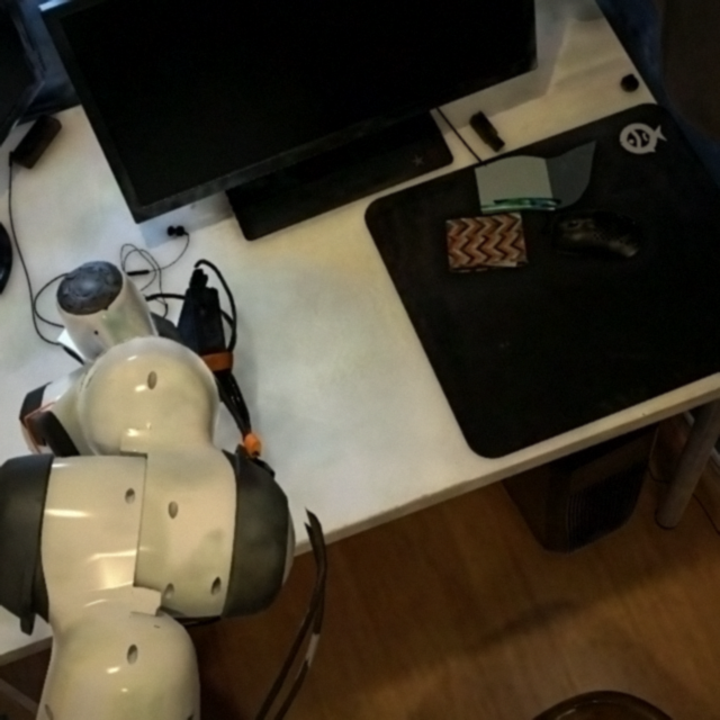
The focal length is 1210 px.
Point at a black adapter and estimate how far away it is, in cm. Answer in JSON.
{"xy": [51, 127], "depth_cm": 171.8}
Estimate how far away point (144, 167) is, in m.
1.492
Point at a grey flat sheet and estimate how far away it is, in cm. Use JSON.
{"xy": [512, 177], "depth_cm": 162.7}
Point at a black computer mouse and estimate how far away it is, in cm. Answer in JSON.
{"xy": [608, 237], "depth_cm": 154.7}
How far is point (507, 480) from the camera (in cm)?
216.5
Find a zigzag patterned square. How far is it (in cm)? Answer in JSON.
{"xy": [500, 250], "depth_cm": 157.1}
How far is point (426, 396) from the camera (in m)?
1.506
